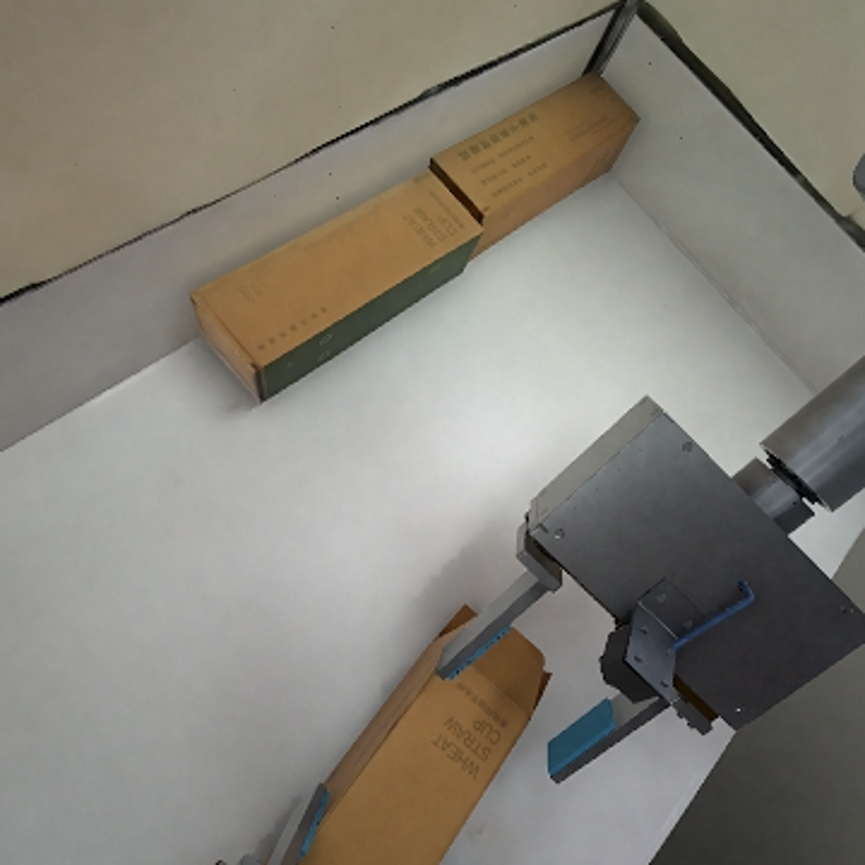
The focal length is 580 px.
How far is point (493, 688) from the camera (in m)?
0.350
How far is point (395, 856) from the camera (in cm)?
31.0
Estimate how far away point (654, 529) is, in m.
0.261
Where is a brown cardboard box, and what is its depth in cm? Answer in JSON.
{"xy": [484, 169], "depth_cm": 46.7}
